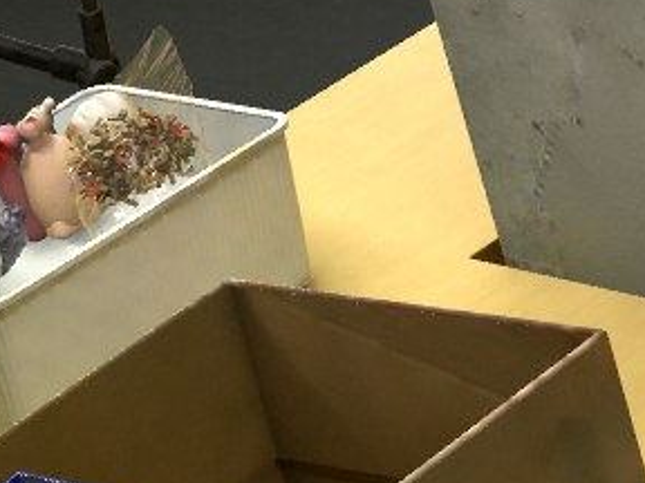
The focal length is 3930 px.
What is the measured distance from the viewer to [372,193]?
148.23 inches

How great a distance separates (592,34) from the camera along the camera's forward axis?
3300mm

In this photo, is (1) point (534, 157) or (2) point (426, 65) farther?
(2) point (426, 65)

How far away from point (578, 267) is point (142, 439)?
0.614 metres

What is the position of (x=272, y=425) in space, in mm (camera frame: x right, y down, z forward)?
(-40, 145, 3086)

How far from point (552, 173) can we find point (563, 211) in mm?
38

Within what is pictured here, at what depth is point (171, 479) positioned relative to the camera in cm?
302.3

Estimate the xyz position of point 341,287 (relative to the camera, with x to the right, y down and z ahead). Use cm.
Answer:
(1.7, 4.2, 359.4)

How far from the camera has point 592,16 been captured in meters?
3.288

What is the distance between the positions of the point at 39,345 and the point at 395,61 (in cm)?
77.3

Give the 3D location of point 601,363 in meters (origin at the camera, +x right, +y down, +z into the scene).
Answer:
(0.197, 0.086, 2.782)

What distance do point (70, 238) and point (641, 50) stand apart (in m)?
0.646

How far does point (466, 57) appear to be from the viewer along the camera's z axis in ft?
11.303

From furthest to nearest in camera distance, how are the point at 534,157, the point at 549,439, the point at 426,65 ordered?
the point at 426,65 → the point at 534,157 → the point at 549,439

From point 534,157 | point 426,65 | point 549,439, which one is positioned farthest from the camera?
point 426,65

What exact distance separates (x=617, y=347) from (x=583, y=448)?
1.840 feet

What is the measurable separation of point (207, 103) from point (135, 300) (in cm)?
24.7

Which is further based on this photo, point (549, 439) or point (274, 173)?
point (274, 173)

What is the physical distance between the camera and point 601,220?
3415 mm

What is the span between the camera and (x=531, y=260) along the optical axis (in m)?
3.520

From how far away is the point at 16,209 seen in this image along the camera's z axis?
3.533 m

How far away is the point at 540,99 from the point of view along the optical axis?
3.396m

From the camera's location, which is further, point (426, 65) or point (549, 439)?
point (426, 65)
